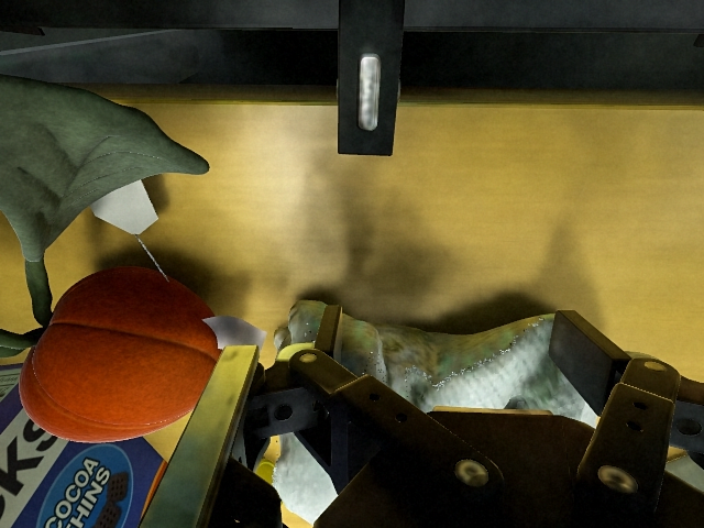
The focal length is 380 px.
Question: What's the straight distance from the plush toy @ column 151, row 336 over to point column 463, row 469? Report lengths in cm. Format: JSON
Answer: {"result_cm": 12.3}

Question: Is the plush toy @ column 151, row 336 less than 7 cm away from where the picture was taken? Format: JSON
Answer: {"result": false}

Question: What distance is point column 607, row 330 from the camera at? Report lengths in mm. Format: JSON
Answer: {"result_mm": 207}

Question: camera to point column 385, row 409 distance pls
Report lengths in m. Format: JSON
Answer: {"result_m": 0.085}

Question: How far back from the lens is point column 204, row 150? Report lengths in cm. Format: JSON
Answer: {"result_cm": 15.7}

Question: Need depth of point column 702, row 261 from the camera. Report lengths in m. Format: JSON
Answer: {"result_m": 0.180}

